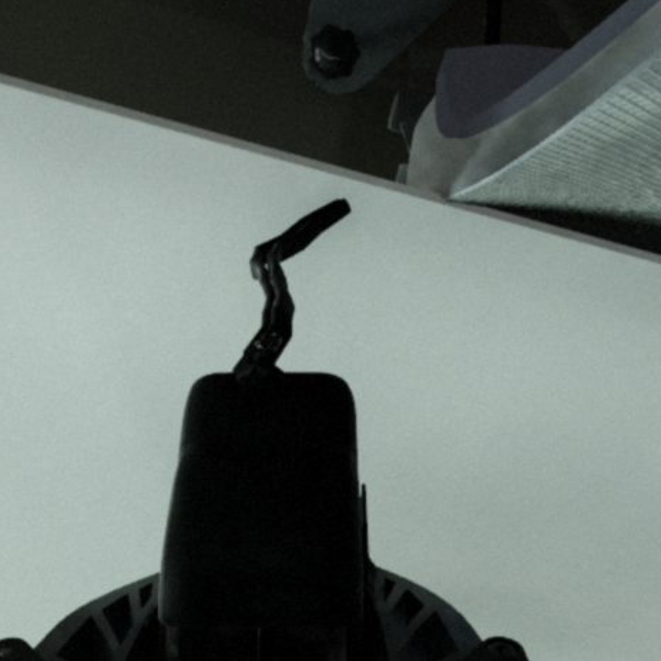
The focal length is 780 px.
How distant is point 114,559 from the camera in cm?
44.5

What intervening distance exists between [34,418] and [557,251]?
0.921 ft

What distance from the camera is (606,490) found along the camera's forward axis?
0.43m

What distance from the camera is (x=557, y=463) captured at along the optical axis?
425 millimetres

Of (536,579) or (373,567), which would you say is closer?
(373,567)

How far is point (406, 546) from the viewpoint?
44.4 centimetres

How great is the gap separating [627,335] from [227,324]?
20.2 centimetres

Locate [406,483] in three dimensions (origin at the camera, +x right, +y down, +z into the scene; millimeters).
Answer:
(42, 84, 429)

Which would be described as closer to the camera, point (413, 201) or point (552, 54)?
point (413, 201)

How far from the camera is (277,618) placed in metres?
0.15

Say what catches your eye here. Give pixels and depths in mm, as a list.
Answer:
- tape measure (274, 637): 150 mm

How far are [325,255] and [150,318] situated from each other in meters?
0.09

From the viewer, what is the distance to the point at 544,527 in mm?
441

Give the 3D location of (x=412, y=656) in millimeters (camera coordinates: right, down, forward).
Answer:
(17, 67, 161)

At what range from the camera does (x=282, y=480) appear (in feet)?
0.54

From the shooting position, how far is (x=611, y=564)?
45.0cm

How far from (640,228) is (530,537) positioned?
182 mm

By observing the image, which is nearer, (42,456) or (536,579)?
(42,456)
